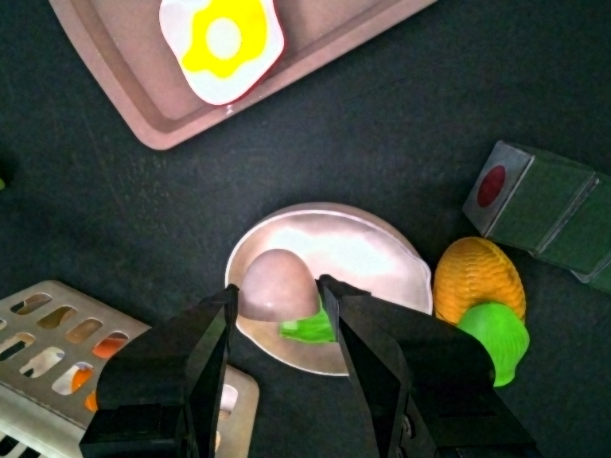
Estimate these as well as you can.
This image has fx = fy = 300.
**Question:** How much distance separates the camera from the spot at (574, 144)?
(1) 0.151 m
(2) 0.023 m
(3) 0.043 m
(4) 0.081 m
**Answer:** (1)

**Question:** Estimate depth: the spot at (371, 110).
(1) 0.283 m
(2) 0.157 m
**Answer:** (2)

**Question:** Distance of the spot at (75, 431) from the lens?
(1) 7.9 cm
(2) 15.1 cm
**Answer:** (2)

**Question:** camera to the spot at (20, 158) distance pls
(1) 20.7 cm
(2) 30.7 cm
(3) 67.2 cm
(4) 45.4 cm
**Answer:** (1)

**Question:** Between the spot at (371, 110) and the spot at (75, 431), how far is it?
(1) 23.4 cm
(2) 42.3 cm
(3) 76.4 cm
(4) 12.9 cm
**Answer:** (1)

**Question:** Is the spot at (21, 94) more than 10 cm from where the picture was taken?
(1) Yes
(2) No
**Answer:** (1)

